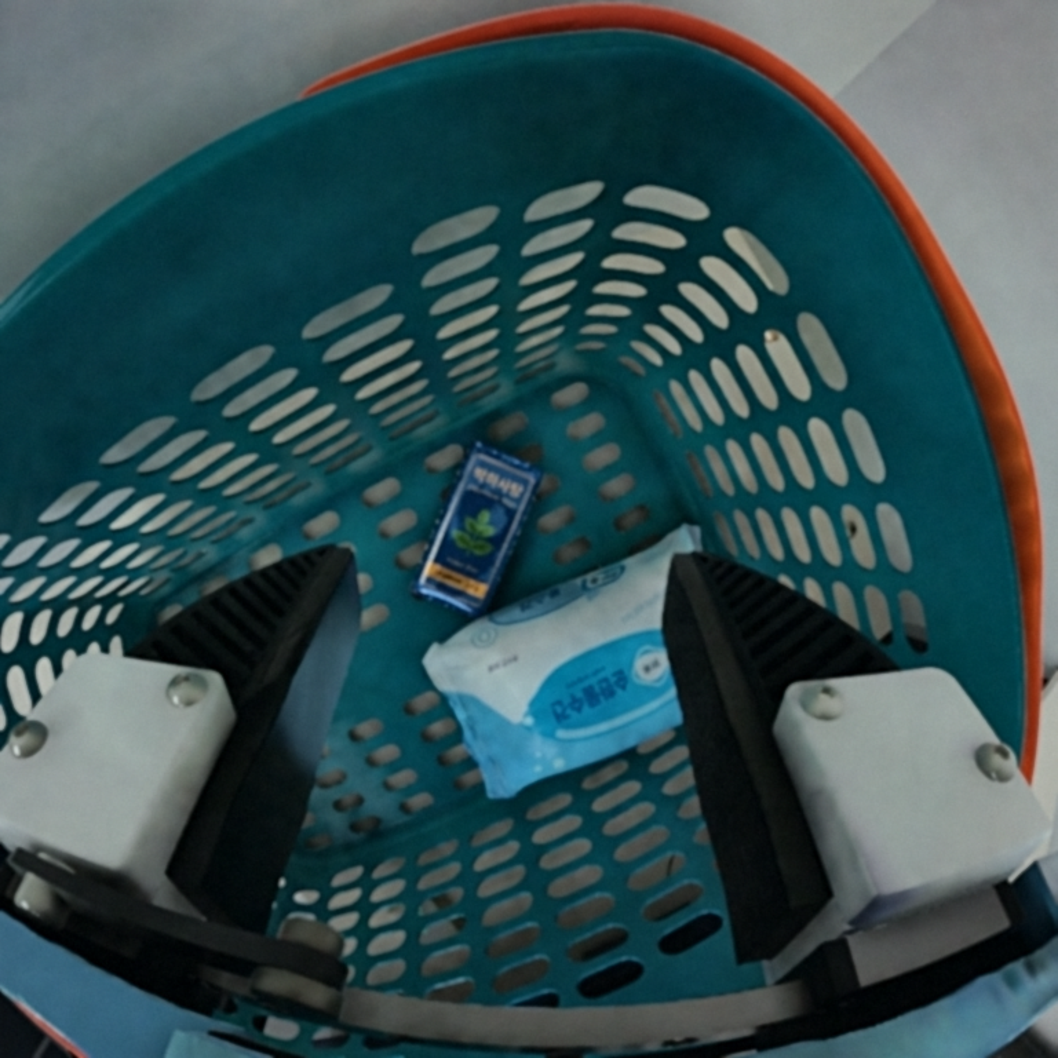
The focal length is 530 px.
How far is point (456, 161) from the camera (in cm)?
8.6
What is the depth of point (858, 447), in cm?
28.4
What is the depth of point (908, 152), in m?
0.141
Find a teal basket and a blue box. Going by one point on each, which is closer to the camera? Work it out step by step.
Teal basket: at (99, 346), depth ~ 7.3 cm
Blue box: at (466, 561), depth ~ 24.7 cm
Depths: 7.3 < 24.7
Closer: teal basket
